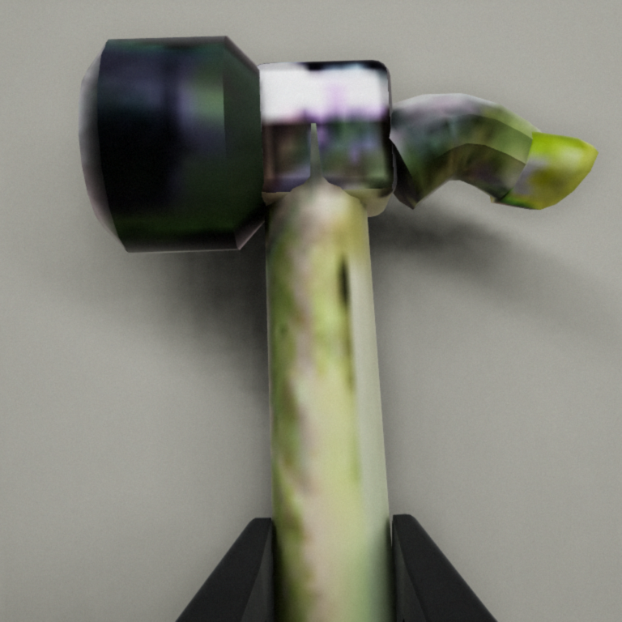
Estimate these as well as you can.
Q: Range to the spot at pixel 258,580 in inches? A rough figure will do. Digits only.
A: 3
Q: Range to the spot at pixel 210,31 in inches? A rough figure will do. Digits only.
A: 6
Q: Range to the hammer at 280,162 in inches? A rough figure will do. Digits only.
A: 4
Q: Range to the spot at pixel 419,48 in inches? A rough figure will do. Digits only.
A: 6
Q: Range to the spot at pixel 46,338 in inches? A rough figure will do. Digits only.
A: 6
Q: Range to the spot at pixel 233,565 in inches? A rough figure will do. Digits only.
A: 3
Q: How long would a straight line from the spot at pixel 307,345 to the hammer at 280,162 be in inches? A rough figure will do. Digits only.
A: 1
